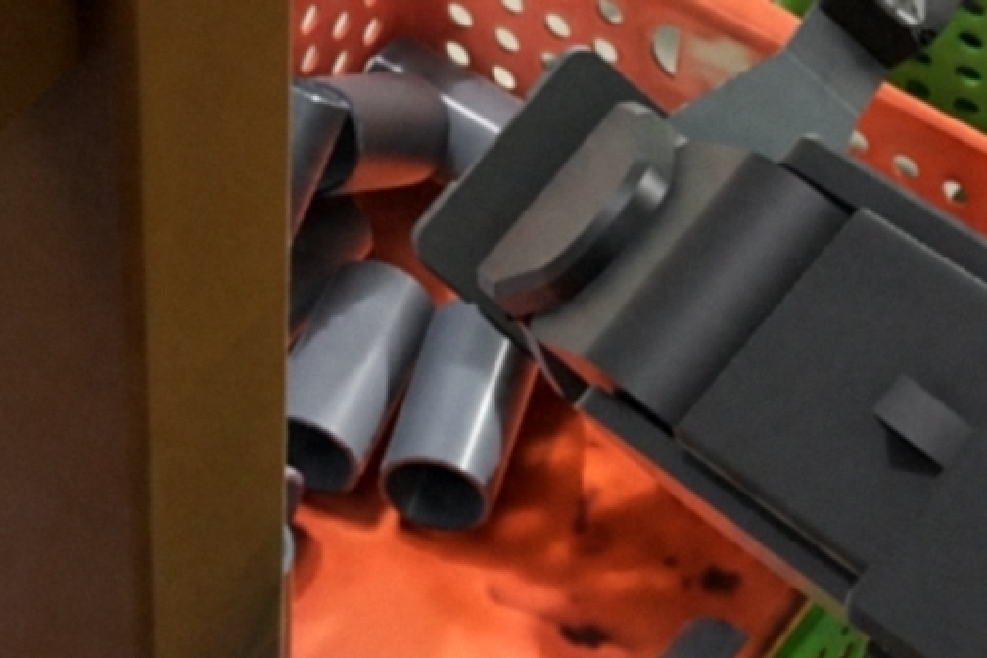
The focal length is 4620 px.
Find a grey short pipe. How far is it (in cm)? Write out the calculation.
Location: (463, 408)
Edges: (404, 399), (514, 437)
Span in pixels = √((514 − 404)² + (437 − 399)²) = 116 px
Actual span ≈ 3.0 cm
Depth = focal length × actual span / span in pixels = 4620 × 3.0 / 116 = 119.5 cm
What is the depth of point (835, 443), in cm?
91.9
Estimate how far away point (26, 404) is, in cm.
62.8
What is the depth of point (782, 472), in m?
0.925
